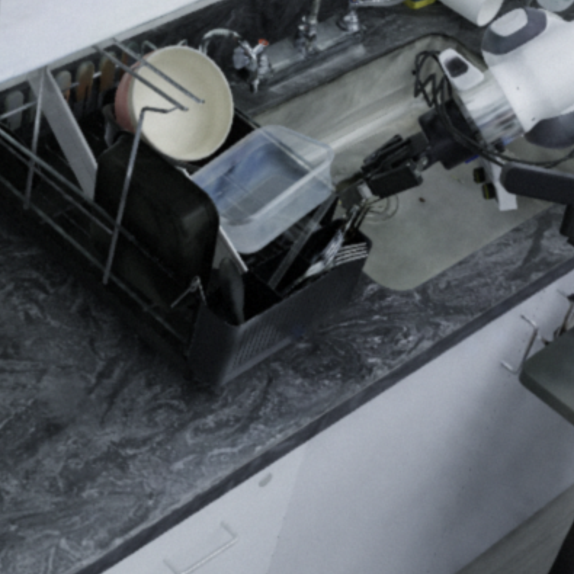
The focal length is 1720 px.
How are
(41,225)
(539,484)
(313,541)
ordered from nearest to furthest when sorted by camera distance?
(41,225) → (313,541) → (539,484)

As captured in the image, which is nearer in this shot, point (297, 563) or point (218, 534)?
point (218, 534)

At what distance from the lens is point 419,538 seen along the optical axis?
109.57 inches

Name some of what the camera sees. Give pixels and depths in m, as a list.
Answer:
- black dish rack (51, 225): 2.243 m

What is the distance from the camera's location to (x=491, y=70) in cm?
201.3

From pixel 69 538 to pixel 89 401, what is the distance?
0.675ft

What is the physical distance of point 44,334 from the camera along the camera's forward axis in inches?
83.80

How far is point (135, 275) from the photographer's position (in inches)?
82.98

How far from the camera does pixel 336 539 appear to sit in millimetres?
2495

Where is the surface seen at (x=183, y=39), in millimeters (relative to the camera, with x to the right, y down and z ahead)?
(-147, -353, 2441)

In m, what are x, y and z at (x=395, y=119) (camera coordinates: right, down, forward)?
(0.178, -0.273, 2.807)

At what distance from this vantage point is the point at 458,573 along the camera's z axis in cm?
308.6

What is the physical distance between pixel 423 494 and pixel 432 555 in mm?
276

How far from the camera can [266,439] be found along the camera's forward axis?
2.077m

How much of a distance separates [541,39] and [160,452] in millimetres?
659

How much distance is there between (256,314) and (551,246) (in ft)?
1.809

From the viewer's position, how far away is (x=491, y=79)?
2.003m

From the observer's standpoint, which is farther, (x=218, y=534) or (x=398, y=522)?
(x=398, y=522)
